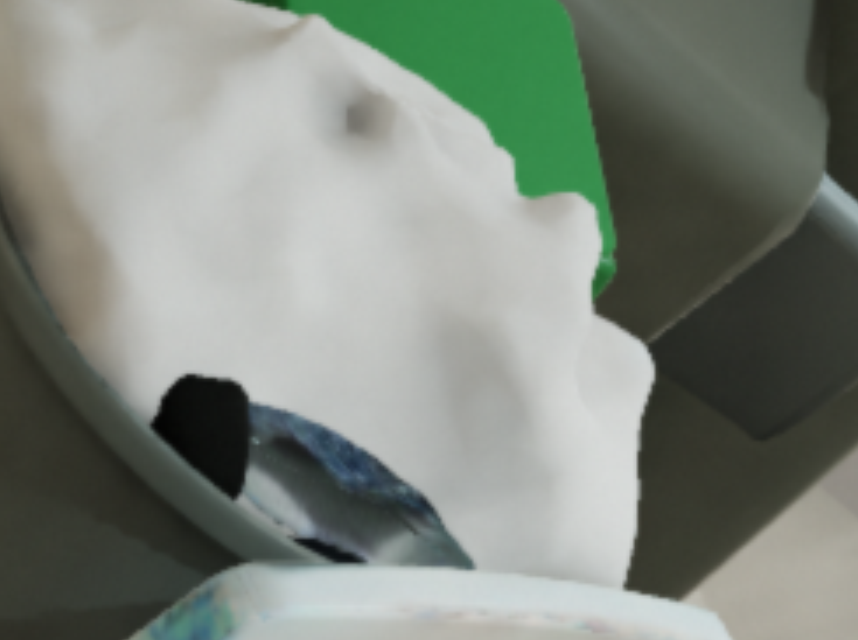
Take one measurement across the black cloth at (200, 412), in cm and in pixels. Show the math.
Physical size ≈ 4.6 cm
Endpoints: (172, 388), (247, 453)
Size in pixels = √((247 - 172)² + (453 - 388)²) = 99 px
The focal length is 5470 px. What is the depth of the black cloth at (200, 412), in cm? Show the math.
Distance from the camera = focal length · physical size / size in pixels = 5470 · 4.6 / 99 = 254.2 cm
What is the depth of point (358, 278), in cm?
246.3
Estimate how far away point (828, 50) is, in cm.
372.7
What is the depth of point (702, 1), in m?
3.62
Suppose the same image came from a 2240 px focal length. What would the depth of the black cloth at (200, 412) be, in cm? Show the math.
Distance from the camera = focal length · physical size / size in pixels = 2240 · 4.6 / 99 = 104.1 cm
